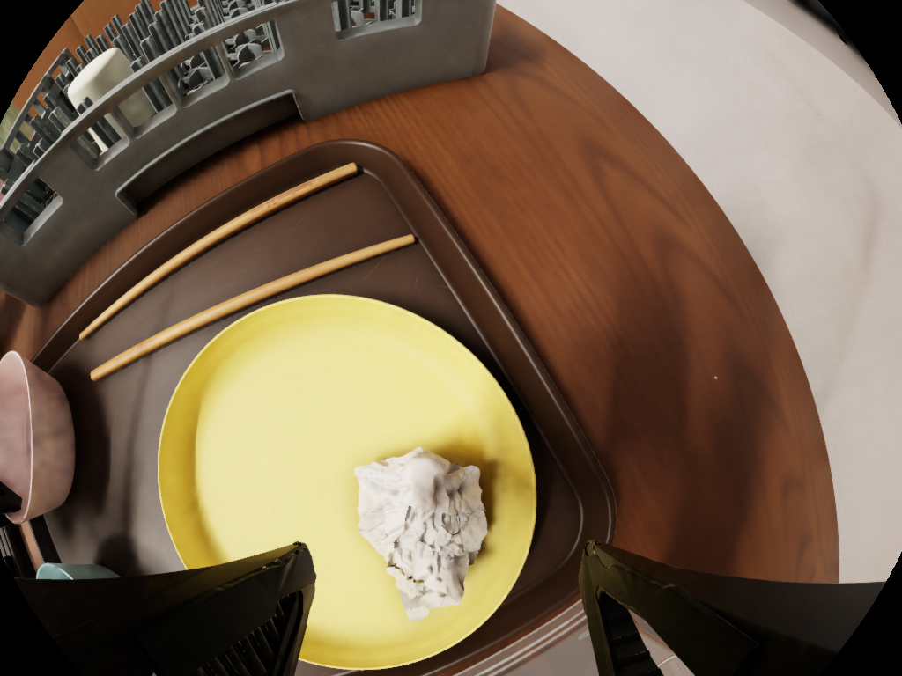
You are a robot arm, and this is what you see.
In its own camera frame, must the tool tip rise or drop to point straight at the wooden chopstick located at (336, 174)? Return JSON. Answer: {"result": "up"}
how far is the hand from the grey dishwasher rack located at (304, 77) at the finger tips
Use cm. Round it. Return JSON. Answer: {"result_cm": 27}
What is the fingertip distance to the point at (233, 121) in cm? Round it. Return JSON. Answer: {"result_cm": 29}
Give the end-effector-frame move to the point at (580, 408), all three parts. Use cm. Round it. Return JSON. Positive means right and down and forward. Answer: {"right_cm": 7, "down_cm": -2, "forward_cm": 11}
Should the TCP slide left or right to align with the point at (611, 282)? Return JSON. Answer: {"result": "right"}
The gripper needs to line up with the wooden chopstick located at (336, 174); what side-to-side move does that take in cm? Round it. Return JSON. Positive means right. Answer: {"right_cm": -7}
